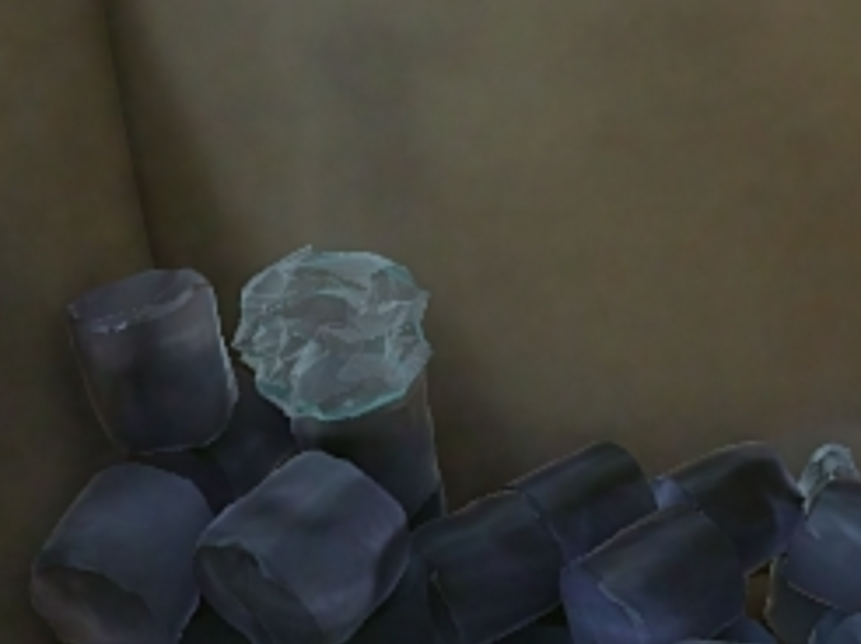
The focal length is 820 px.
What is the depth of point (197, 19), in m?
0.316
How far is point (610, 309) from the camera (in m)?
0.347
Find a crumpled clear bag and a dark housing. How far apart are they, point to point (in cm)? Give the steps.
Crumpled clear bag: at (306, 358), depth ≈ 28.6 cm
Dark housing: at (484, 558), depth ≈ 29.8 cm
Gap in the image plane ≈ 10.1 cm
Depth gap = 29.8 − 28.6 = 1.2 cm
Distance = √(gap in the image plane² + depth gap²) = √(10.1² + 1.2²) = 10.2 cm
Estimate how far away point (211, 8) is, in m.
0.314
